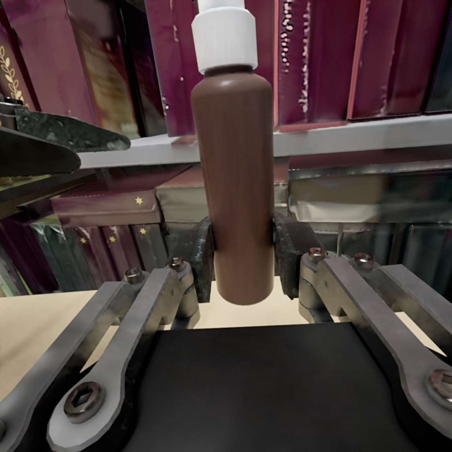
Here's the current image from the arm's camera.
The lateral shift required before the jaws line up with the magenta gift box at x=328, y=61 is 97mm right.
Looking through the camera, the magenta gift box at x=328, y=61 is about 257mm away.
